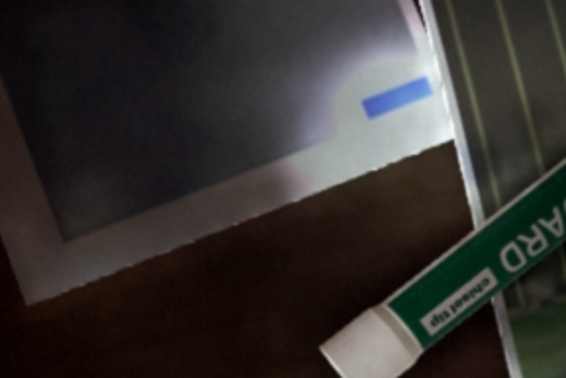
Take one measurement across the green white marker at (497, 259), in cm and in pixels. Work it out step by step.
True span ≈ 1.5 cm
Edges: (474, 229), (514, 280)
Apparent span = √((514 − 474)² + (280 − 229)²) = 65 px
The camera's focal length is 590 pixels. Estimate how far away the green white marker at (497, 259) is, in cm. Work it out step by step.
Distance = focal length × true span / apparent span = 590 × 1.5 / 65 = 13.6 cm
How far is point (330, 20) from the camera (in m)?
0.16
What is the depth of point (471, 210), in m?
0.16
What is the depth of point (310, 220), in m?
0.16
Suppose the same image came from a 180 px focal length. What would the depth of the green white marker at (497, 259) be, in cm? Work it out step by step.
Distance = focal length × true span / apparent span = 180 × 1.5 / 65 = 4.2 cm
